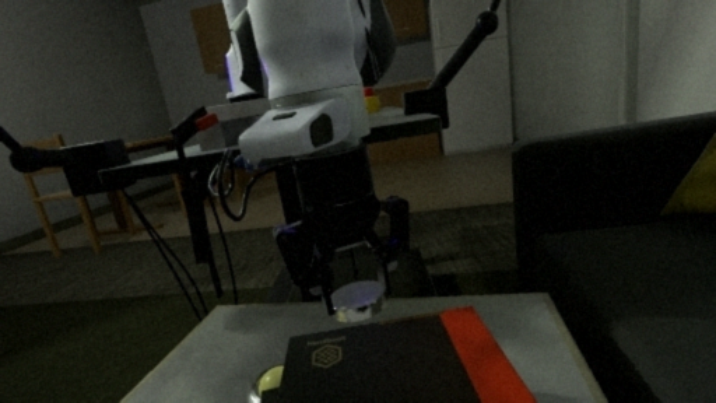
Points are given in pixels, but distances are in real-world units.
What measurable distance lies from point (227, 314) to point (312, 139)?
1.539 ft

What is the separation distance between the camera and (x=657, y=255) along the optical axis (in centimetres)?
65.8

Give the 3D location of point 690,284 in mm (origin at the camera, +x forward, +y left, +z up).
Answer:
(558, -491, -123)

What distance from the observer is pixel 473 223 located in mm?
2150

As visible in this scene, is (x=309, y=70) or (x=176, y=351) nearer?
(x=309, y=70)

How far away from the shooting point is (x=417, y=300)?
590 mm

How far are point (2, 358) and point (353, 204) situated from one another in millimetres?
1891

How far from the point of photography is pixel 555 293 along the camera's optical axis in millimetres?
727

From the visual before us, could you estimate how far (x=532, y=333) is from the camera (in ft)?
1.547

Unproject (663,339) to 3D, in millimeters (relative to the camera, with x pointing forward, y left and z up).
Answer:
(467, -378, -170)

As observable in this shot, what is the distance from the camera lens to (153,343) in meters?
1.422

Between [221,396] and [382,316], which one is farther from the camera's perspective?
[382,316]

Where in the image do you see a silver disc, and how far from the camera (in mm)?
(355, 305), 385 mm

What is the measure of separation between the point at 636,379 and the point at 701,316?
0.136 metres

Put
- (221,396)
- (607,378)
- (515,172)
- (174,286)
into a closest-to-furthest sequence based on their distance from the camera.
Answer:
1. (221,396)
2. (607,378)
3. (515,172)
4. (174,286)

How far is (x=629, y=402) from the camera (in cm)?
47.0

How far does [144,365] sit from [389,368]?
4.429 ft

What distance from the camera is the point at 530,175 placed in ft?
2.701
